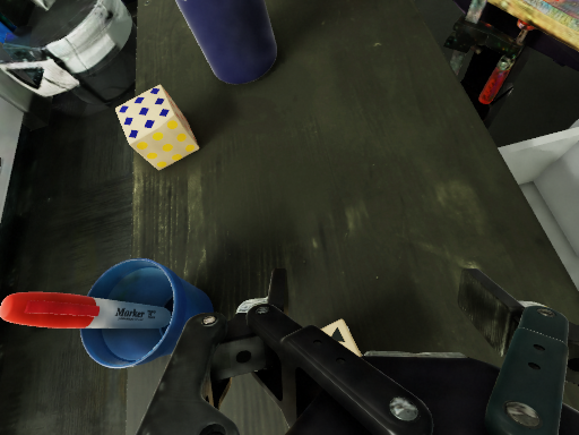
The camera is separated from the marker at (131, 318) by 9 inches.
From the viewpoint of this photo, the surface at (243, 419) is 10 inches away.
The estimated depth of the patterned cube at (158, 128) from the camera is 12 inches.
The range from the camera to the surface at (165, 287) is 11 inches.
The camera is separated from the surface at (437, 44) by 14 inches.
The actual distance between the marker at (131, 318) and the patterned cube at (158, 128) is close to 7 inches.
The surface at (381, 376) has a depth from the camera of 3 inches.
